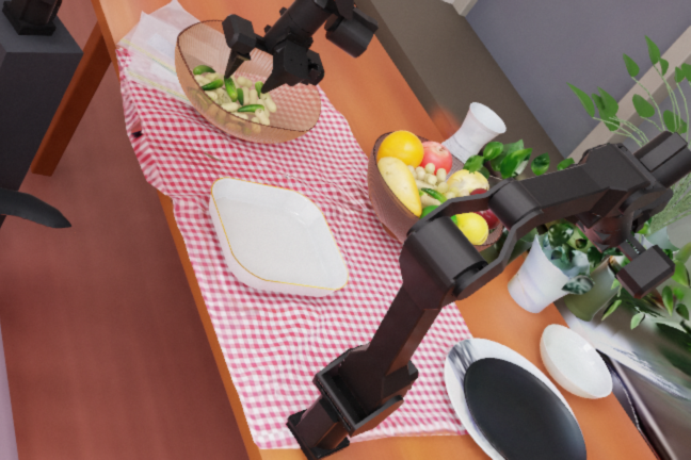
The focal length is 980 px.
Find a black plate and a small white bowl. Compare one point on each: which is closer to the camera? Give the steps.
Black plate: pixel (514, 419), depth ~ 145.3 cm
Small white bowl: pixel (581, 371), depth ~ 165.6 cm
Compare the depths: 145.3 < 165.6
Closer: black plate
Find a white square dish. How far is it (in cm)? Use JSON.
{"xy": [275, 235], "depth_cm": 147.0}
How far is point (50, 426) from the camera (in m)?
1.958
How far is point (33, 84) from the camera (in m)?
1.552
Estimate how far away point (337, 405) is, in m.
1.149
